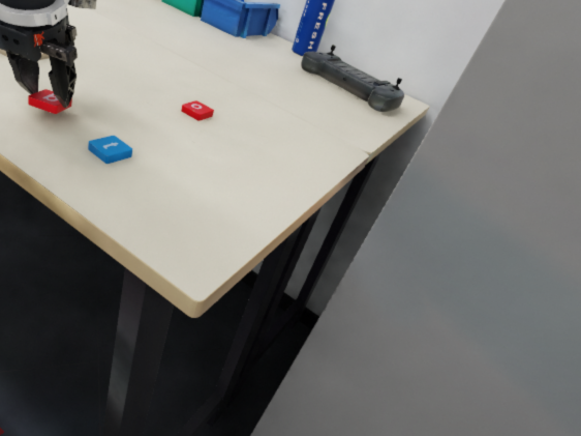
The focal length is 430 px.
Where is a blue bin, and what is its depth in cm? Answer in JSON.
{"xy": [232, 18], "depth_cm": 92.6}
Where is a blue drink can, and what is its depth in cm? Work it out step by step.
Location: (308, 28)
Endpoints: (300, 17), (326, 25)
Size in the image = √((326 - 300)² + (25 - 17)²) = 27 px
Real size ≈ 5.9 cm
Distance = focal length · real size / size in the image = 430 · 5.9 / 27 = 94.0 cm
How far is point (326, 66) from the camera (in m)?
0.850
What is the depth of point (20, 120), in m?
0.440
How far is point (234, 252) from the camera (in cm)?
36.8
